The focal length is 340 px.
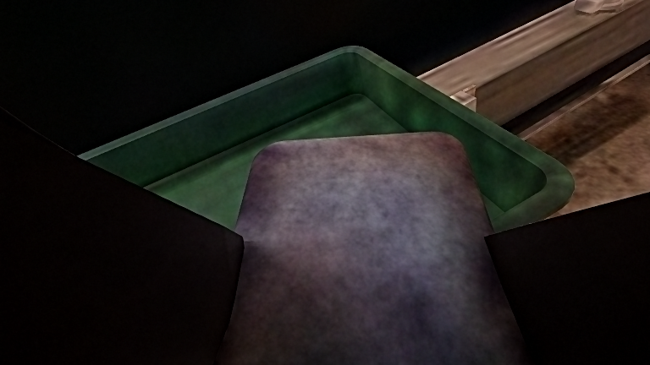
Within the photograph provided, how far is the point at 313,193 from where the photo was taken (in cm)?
10.8

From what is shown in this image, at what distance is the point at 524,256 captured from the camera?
7.5 centimetres

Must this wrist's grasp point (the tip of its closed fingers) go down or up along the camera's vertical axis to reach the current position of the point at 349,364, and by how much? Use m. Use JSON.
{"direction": "down", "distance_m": 0.020}

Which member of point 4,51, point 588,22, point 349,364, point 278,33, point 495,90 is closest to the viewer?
point 349,364

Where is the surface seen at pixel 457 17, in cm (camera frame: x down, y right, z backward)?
(-29.0, 23.2, -60.1)

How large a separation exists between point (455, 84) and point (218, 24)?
0.396 meters

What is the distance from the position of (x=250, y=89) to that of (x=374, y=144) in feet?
0.911

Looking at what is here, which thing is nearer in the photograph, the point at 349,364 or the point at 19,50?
the point at 349,364

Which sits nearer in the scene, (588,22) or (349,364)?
(349,364)

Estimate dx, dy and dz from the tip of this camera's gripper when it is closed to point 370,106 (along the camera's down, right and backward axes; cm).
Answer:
(-10.8, 4.3, -30.4)

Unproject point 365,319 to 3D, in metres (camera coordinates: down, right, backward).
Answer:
(0.032, 0.009, -0.080)

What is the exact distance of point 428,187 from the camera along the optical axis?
0.349ft

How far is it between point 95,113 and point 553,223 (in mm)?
462

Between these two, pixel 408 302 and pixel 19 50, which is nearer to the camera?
pixel 408 302

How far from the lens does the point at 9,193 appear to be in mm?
27

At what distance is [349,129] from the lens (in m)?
0.375

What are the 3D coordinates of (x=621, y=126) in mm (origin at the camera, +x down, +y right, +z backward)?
(-153, 805, -933)

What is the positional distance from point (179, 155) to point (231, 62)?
15.4 centimetres

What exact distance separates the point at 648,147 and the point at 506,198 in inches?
36.14

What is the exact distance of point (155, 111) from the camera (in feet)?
1.410

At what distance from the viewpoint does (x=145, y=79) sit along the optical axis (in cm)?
40.5

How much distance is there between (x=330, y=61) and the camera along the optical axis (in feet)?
1.281

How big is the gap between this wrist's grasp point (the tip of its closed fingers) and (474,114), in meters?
0.219

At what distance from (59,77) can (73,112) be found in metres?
0.041

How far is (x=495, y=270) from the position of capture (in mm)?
87

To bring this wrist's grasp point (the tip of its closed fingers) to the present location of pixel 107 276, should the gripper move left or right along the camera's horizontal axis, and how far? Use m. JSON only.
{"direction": "left", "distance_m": 0.034}

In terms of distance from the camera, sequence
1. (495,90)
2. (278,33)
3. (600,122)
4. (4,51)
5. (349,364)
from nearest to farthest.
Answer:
(349,364) < (4,51) < (278,33) < (495,90) < (600,122)
